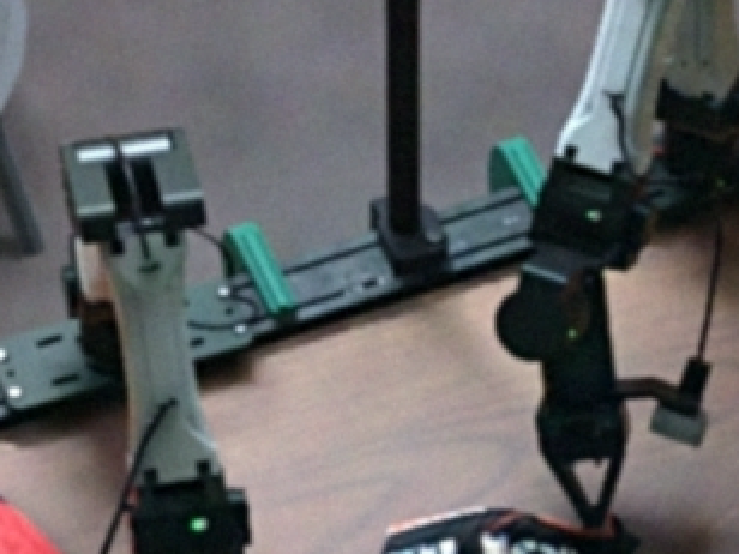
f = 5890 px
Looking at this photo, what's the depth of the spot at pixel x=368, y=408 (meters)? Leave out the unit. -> 4.62
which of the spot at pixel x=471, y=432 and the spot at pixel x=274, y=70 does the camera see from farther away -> spot at pixel x=274, y=70
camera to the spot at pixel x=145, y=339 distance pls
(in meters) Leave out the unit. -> 4.21
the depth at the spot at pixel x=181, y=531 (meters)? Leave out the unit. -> 4.23
